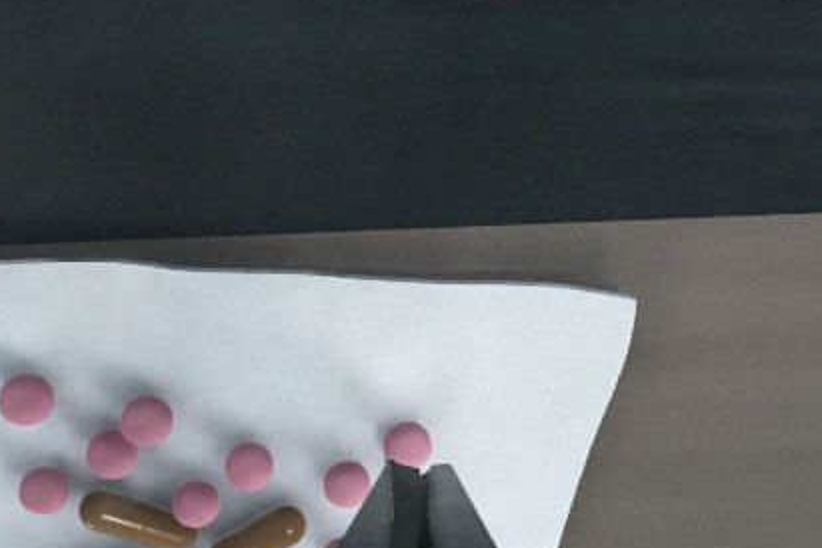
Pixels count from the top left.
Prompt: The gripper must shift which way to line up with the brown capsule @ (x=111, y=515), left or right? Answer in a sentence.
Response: In the photo, the brown capsule @ (x=111, y=515) is found to the left of the gripper.

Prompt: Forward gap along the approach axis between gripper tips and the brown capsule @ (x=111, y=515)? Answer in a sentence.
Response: Along where the gripper points, the separation between its tips and the brown capsule @ (x=111, y=515) is 0.6 inches.

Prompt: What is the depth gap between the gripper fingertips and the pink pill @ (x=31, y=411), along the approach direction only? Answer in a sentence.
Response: Depth-wise, along the approach, the pink pill @ (x=31, y=411) lies in front of the fingers by 0.7 inches.

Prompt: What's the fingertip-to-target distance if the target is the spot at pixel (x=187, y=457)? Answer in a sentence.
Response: The spot at pixel (x=187, y=457) is located 2.1 inches from the end effector's fingertips.

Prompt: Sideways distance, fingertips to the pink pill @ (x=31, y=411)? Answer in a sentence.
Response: The side offset from the fingertips to the pink pill @ (x=31, y=411) works out to 2.2 inches to the left.

